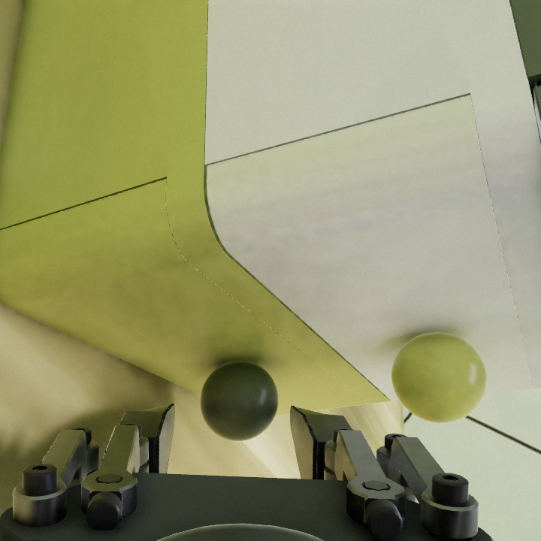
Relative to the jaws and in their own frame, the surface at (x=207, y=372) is 0.9 cm left, 1.2 cm up and 1.4 cm forward.
